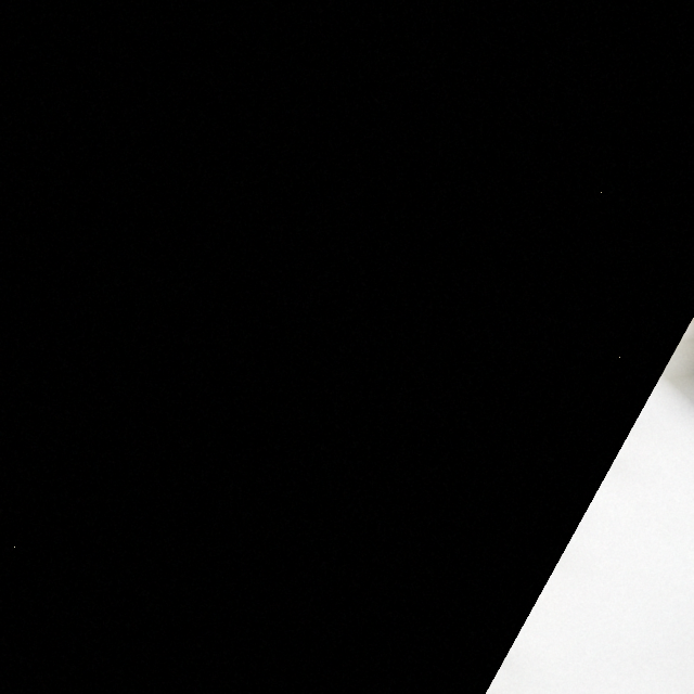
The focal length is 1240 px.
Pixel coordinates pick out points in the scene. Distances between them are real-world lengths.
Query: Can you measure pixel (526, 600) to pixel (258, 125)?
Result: 6.1ft
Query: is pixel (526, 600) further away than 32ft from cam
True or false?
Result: false
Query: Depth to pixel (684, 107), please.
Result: 13.5ft
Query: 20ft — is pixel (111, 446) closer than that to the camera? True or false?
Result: true
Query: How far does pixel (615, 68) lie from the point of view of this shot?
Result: 13.0ft
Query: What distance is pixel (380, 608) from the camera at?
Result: 12.8ft
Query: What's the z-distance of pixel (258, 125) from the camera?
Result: 11.2ft
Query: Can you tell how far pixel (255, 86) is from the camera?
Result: 11.1ft
